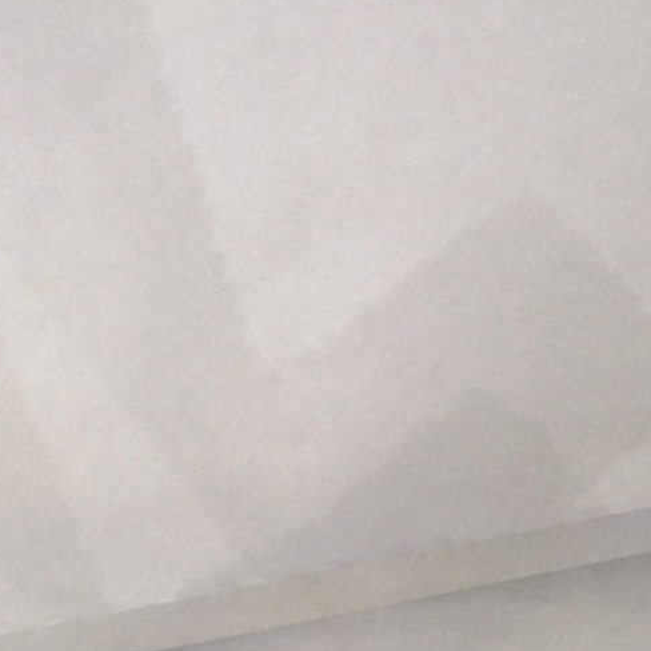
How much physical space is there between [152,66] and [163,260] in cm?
4.3

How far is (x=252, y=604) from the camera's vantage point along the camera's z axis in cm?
90.0

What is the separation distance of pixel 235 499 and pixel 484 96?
11.2 cm

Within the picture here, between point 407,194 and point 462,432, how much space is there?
0.071m

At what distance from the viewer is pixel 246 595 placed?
2.927ft

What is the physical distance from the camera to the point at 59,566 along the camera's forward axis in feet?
1.139

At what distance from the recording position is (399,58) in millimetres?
267

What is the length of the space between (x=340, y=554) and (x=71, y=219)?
121 mm

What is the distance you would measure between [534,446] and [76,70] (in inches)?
5.61

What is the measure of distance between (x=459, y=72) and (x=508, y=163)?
0.024m

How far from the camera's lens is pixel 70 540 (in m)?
0.341

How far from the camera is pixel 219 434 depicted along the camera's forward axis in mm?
325

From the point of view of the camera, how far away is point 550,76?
27.6 centimetres

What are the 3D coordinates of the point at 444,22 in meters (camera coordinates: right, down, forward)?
(0.019, -0.050, 0.263)

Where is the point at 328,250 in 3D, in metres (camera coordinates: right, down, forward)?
(0.001, -0.014, 0.294)

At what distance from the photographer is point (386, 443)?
337mm

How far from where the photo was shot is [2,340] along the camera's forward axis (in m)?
0.295

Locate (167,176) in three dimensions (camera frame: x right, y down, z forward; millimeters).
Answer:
(-28, -26, 275)
